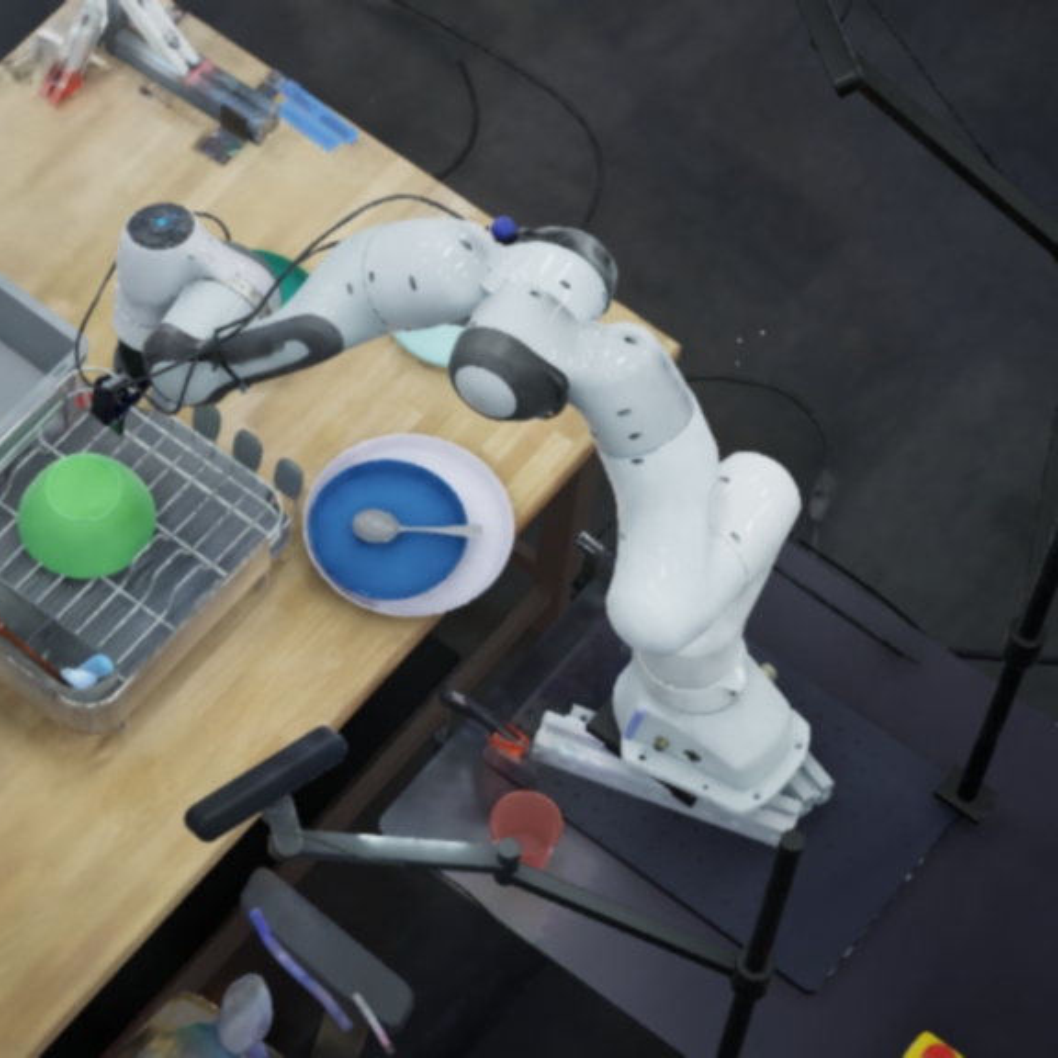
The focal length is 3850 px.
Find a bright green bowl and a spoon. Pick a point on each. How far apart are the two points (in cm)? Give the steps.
Bright green bowl: at (79, 539), depth ~ 433.4 cm
Spoon: at (364, 528), depth ~ 445.7 cm
Difference in the image plane ~ 32.1 cm
Depth difference = 445.7 - 433.4 = 12.3 cm
Straight-line distance = sqrt(difference in the image plane**2 + depth difference**2) = sqrt(32.1**2 + 12.3**2) = 34.4 cm
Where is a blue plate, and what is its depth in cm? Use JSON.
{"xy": [425, 491], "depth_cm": 448.9}
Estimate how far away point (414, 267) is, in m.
3.825
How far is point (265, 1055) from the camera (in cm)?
428.6
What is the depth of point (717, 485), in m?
3.978
